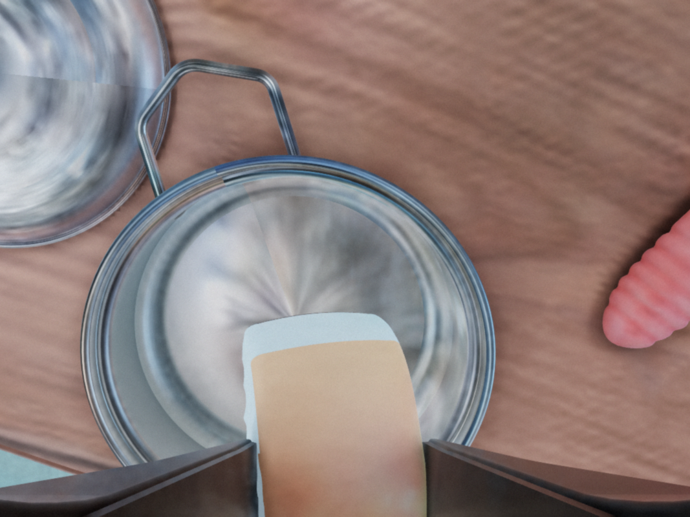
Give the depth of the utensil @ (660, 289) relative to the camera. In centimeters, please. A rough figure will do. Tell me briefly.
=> In this image, the depth of the utensil @ (660, 289) is roughly 17 cm.
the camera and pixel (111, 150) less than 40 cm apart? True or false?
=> True.
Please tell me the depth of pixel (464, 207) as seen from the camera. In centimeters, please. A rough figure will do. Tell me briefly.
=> The depth of pixel (464, 207) is 18 cm.
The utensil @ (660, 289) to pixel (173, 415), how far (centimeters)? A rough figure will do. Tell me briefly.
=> As the crow flies, the utensil @ (660, 289) to pixel (173, 415) is 14 cm.
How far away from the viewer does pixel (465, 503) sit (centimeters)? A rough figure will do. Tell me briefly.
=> The distance from the camera to pixel (465, 503) is 7 cm.
